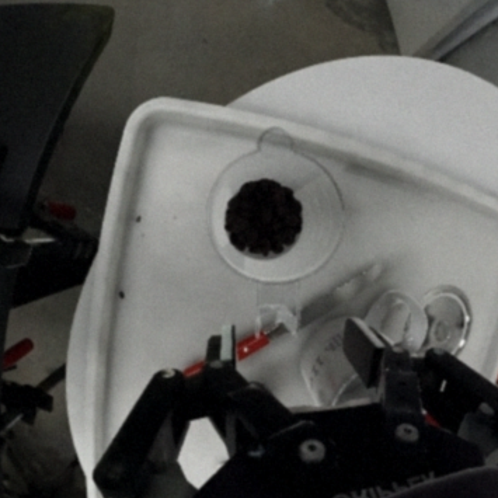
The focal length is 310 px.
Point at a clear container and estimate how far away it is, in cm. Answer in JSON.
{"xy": [312, 180], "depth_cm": 20.0}
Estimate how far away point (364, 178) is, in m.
0.261
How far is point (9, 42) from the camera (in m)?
0.187
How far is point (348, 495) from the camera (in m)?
0.056
